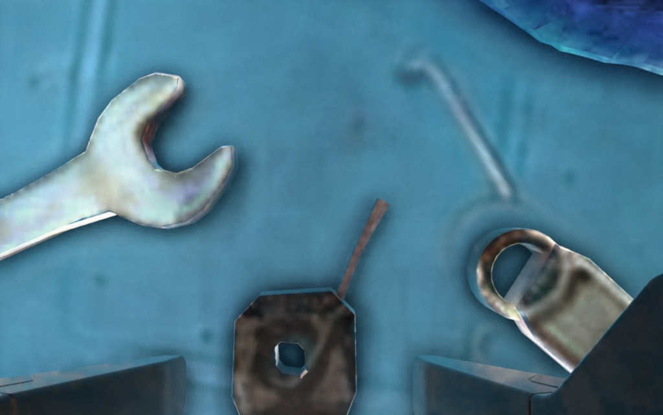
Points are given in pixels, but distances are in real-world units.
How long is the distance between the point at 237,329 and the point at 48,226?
0.144 feet

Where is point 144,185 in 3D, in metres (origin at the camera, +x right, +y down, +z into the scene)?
(-0.038, -0.005, 0.106)

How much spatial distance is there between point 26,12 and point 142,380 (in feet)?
0.28

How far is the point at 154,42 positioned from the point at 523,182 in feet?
0.28

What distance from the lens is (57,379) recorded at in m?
0.07

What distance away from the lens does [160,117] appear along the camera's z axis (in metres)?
0.11

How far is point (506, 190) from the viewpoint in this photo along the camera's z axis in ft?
0.37

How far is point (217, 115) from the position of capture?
11.4 cm

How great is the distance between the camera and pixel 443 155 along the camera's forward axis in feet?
0.37

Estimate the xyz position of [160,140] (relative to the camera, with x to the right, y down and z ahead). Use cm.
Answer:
(-3.8, -1.5, 11.4)

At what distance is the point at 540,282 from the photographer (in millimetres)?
103

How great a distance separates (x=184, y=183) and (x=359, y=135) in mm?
39

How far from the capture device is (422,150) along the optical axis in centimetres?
11.4

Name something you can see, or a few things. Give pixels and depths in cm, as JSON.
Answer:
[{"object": "adjustable wrench", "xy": [564, 286], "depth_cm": 10.3}, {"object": "combination wrench", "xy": [74, 200], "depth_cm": 10.6}]

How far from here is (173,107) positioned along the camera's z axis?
0.370ft
